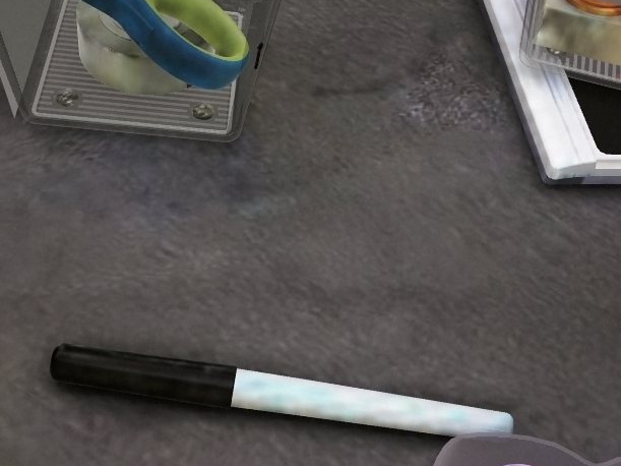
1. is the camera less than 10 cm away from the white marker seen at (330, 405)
no
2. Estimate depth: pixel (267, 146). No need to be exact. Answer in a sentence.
I'd say 37 cm.
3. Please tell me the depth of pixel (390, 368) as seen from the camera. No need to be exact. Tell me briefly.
Roughly 31 cm.
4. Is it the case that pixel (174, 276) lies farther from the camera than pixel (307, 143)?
no
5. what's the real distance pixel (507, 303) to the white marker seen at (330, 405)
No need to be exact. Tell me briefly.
Roughly 8 cm.
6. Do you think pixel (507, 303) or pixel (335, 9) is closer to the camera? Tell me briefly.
Pixel (507, 303), it seems.
